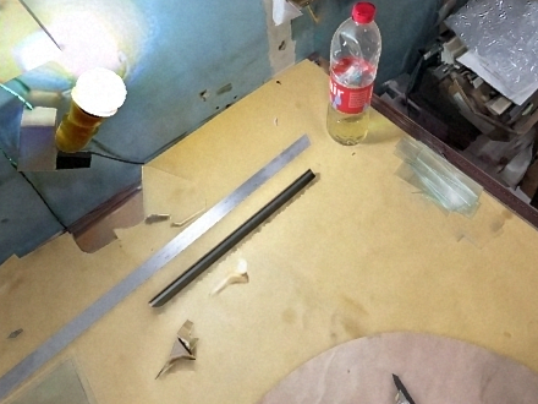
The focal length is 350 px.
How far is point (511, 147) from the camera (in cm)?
126.7
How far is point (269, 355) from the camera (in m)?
0.54
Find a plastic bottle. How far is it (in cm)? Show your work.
Pixel: (342, 115)
Edges: (330, 78), (372, 85)
Size in pixels = √((372 − 330)² + (85 − 78)²) = 43 px
Physical size ≈ 7.4 cm
Distance from the camera = focal length × physical size / size in pixels = 350 × 7.4 / 43 = 60.2 cm
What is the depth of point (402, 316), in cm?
57.3
